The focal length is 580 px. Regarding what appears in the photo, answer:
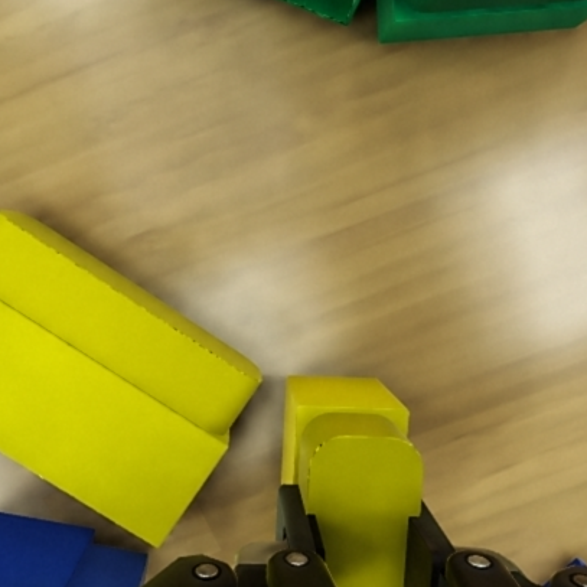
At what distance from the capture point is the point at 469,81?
0.642ft

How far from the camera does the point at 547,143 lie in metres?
0.199

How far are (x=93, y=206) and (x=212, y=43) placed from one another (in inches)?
2.53

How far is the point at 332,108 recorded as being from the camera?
19.2cm

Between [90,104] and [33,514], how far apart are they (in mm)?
140

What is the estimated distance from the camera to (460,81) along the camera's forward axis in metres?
0.195

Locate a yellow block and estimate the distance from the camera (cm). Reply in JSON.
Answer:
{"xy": [147, 397], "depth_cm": 16.3}

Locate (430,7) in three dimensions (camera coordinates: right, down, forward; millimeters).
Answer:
(37, -79, 170)

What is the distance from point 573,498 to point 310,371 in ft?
0.340

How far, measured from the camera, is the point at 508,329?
20.4 cm

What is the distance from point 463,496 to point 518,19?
0.154 meters

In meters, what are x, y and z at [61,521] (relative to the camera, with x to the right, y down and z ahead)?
(-0.082, 0.080, 0.195)

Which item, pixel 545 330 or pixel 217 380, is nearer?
pixel 217 380

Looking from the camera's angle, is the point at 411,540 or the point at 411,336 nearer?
the point at 411,540

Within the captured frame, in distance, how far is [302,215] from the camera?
19.4 centimetres

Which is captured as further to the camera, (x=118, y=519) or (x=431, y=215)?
(x=431, y=215)

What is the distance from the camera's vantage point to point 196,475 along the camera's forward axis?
16.6cm

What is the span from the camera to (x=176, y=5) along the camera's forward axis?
185mm
